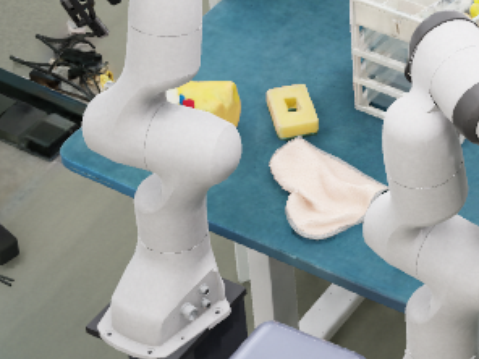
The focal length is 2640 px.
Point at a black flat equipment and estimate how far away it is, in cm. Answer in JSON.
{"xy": [47, 123], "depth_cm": 568.3}
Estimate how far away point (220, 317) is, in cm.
421.3
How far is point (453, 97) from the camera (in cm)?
355.5
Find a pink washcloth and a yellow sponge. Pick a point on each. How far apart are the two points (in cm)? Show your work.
Pink washcloth: at (334, 193), depth ≈ 442.7 cm
Yellow sponge: at (290, 101), depth ≈ 459.1 cm
Offset in the image plane ≈ 18.2 cm
Depth offset = 459.1 - 442.7 = 16.4 cm
Total distance = sqrt(offset in the image plane^2 + depth offset^2) = sqrt(18.2^2 + 16.4^2) = 24.5 cm
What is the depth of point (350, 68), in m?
4.693
